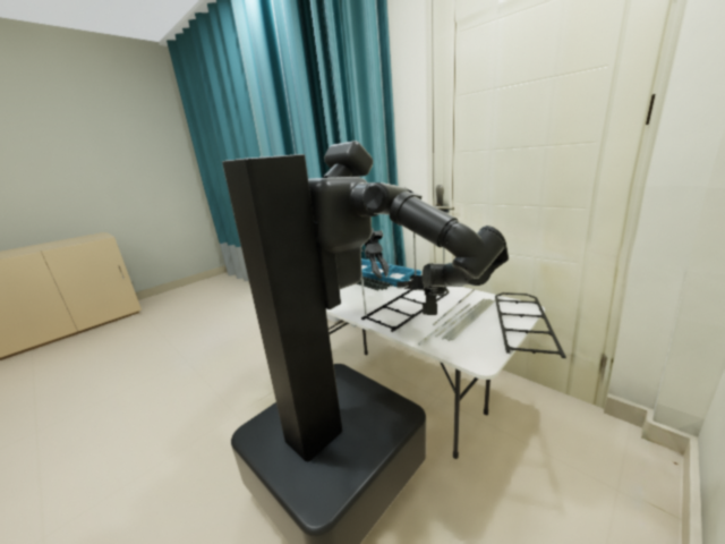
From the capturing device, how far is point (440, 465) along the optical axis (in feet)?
4.600

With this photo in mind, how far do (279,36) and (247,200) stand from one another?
1.888 m

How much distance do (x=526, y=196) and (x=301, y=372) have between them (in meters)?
1.325

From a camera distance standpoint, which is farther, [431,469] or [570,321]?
[570,321]

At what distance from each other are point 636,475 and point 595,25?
5.870ft

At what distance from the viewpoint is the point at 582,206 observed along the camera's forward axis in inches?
54.93

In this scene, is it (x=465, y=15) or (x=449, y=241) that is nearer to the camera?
(x=449, y=241)

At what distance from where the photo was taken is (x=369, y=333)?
2.469m

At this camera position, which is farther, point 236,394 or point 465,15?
point 236,394

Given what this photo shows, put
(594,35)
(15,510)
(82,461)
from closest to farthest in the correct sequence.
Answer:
(594,35) → (15,510) → (82,461)

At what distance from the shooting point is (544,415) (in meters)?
1.607

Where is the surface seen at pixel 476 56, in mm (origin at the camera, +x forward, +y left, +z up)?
(1499, -543, 1030)

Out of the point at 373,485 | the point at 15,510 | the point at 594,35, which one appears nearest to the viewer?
the point at 373,485

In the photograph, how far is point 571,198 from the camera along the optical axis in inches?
55.69

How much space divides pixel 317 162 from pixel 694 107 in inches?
72.64

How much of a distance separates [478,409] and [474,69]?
5.658 ft

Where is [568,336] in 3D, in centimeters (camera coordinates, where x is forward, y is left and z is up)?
(162.3, -106.2, -33.1)

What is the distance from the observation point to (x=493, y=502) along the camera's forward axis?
1238 millimetres

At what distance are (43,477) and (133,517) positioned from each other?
61.9 cm

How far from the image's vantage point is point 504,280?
1.759 m

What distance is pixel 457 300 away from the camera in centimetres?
152.9

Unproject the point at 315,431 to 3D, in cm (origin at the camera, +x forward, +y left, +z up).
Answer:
(110.8, 16.6, -56.2)

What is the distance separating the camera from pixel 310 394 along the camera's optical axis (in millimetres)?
1058
